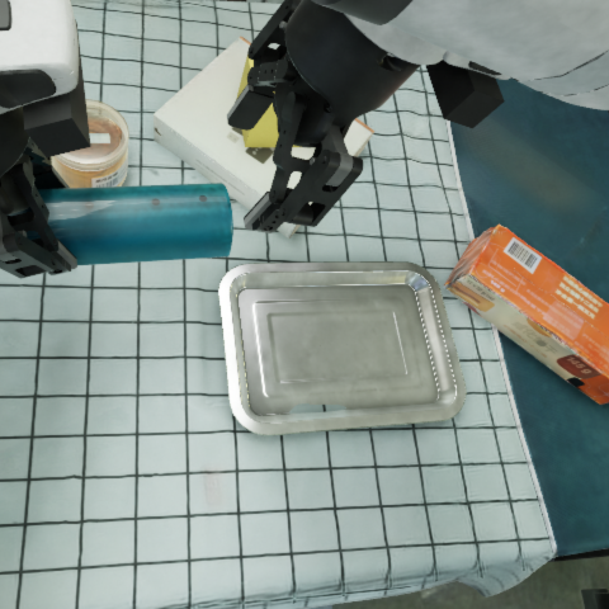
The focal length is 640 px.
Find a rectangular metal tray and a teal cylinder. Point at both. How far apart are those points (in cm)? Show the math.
Rectangular metal tray: pixel (382, 390), depth ≈ 67.4 cm
Teal cylinder: pixel (136, 215), depth ≈ 48.0 cm
Gap across the image ≈ 26.9 cm
Depth gap = 67.4 - 48.0 = 19.4 cm
Distance = sqrt(gap across the image^2 + depth gap^2) = sqrt(26.9^2 + 19.4^2) = 33.2 cm
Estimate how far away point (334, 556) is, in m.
0.59
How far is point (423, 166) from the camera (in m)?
0.81
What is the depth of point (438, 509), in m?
0.64
